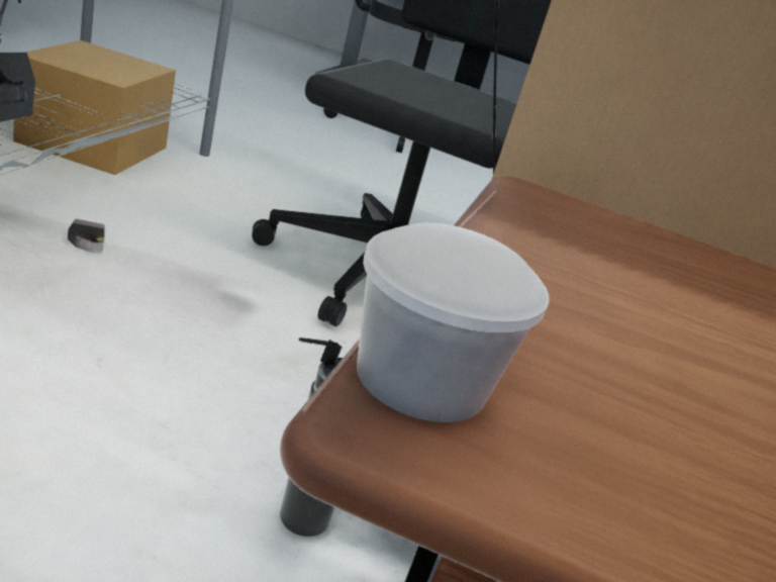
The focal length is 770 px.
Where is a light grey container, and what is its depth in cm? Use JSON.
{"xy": [484, 297], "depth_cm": 26.1}
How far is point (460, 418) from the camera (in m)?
0.29
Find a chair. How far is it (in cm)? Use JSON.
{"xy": [367, 96], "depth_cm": 158.2}
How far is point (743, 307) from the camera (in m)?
0.47
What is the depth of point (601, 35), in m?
0.55
